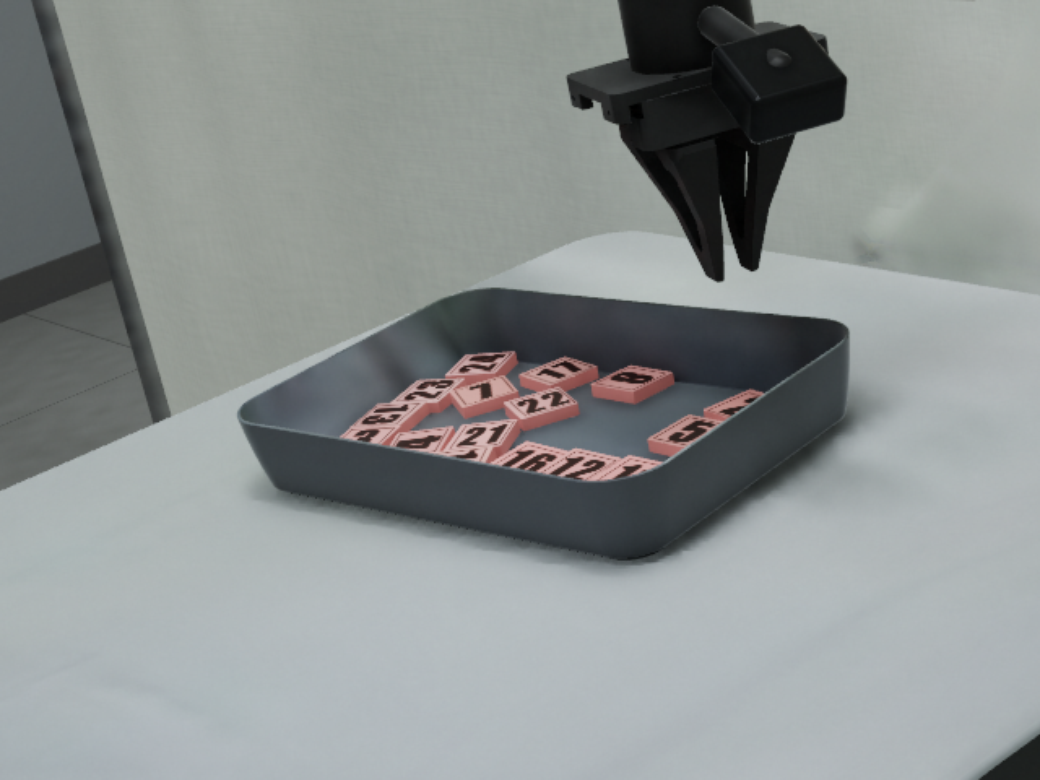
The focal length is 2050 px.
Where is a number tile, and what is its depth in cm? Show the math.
Position in the image: (382, 418)
Edge pixels: (362, 416), (425, 416)
Size in pixels = 425 - 362 = 63 px
Real size ~ 3.3 cm
Depth = focal length * real size / size in pixels = 2050 * 3.3 / 63 = 107.4 cm
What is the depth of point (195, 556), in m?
0.95
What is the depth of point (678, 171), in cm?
87.7
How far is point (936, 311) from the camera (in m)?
1.07
